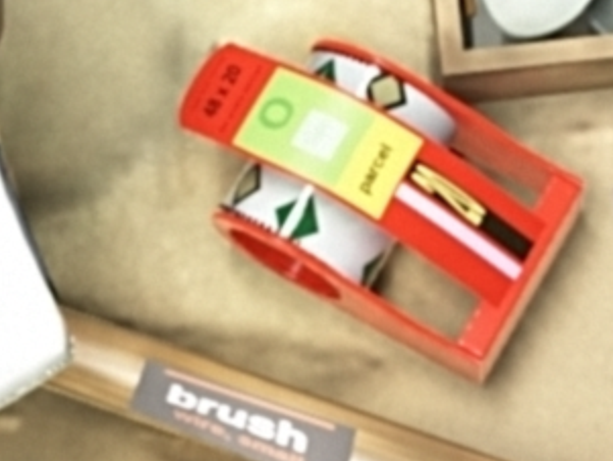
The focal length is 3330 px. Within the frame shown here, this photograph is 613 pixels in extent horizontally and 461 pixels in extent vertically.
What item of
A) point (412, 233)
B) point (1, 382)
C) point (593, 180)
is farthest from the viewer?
point (593, 180)

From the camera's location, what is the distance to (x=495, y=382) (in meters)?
0.87

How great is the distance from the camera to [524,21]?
862 millimetres

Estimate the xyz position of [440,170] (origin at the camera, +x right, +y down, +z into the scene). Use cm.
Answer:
(3.4, -1.5, 83.2)

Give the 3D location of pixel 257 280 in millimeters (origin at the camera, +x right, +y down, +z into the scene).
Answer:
(-13, 13, 880)

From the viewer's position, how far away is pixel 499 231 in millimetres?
841

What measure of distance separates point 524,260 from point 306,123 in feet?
0.22

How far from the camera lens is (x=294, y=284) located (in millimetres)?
879

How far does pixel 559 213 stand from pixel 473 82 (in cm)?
4.4

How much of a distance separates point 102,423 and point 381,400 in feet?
0.24

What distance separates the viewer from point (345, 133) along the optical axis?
829 millimetres

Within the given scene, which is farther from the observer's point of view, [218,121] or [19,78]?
[19,78]

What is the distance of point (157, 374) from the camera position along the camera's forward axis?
0.86 meters

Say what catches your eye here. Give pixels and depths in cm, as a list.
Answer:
- red tape dispenser (294, 202): 83.9 cm

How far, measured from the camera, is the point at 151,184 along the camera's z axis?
0.89 m

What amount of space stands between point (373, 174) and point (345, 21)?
79 millimetres

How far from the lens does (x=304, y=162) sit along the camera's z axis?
0.83 m

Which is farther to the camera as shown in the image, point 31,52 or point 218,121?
point 31,52
